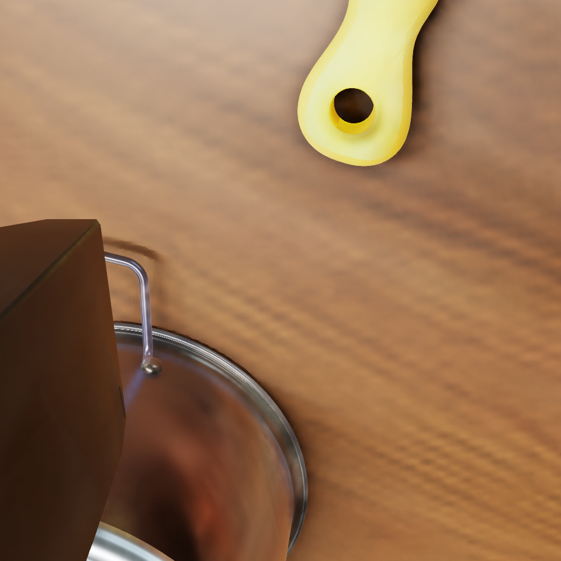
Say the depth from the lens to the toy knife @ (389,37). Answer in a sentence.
In camera coordinates, the toy knife @ (389,37) has a depth of 14.0 centimeters.
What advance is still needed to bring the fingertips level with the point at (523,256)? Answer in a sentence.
Only counting the approach direction, the point at (523,256) is forward of the fingertip plane by 9.7 centimeters.
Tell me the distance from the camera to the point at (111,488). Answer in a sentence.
Along the camera's viewing axis, the point at (111,488) is 13.8 centimeters out.
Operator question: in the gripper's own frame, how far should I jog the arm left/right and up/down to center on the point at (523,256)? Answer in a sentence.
The in-plane displacement from the gripper axis to the point at (523,256) amounts to 3.4 centimeters to the right and 3.9 centimeters down.
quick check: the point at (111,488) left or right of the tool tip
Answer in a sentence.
The lateral correction needed for the point at (111,488) is to the left.
